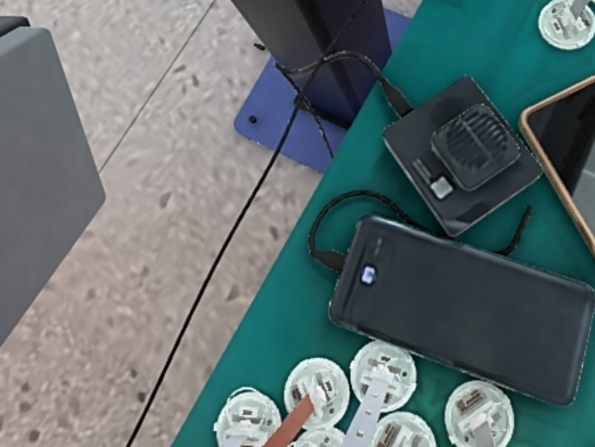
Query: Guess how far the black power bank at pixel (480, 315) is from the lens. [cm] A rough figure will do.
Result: 31 centimeters
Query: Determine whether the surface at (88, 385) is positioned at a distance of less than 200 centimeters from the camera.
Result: Yes
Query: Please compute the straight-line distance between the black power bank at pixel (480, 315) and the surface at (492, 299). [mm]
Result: 12 millimeters
